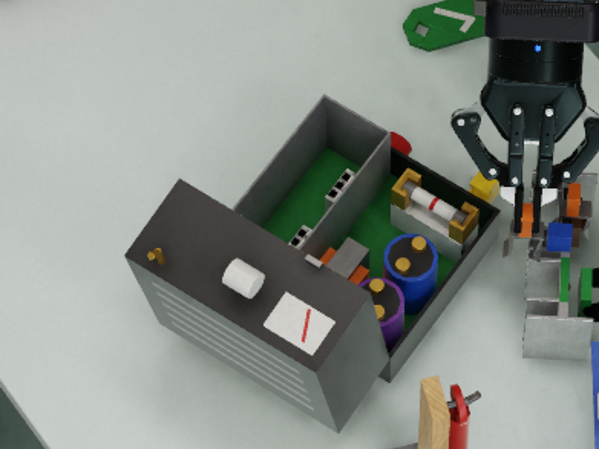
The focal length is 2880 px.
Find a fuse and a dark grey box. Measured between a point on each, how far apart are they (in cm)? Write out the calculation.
Fuse: pixel (429, 199), depth ≈ 241.6 cm
Dark grey box: pixel (343, 258), depth ≈ 240.3 cm
Offset in the image plane ≈ 8.7 cm
Depth offset = 241.6 − 240.3 = 1.3 cm
Straight-line distance = √(offset in the image plane² + depth offset²) = √(8.7² + 1.3²) = 8.8 cm
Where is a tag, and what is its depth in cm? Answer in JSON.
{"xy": [452, 14], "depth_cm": 257.2}
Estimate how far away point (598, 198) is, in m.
2.499
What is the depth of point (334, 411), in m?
2.296
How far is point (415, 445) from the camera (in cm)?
237.1
